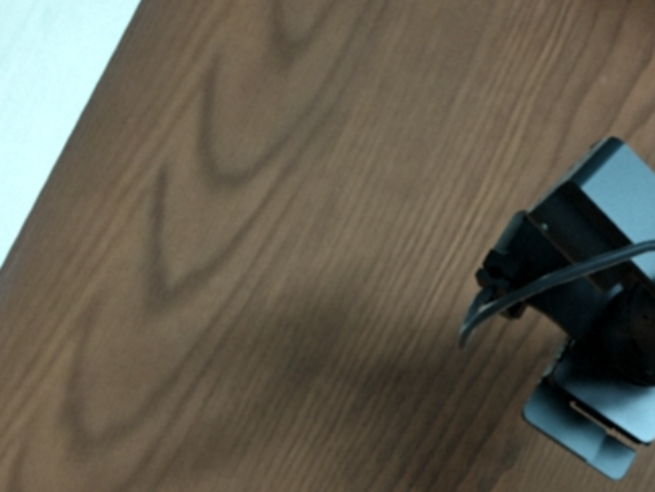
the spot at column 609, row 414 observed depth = 1.81 metres.
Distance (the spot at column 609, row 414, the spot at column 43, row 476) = 0.39 metres.
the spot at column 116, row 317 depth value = 2.09 metres.
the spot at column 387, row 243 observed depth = 2.10 metres.
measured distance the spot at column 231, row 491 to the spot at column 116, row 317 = 0.15 metres.
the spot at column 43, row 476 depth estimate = 2.03 metres.
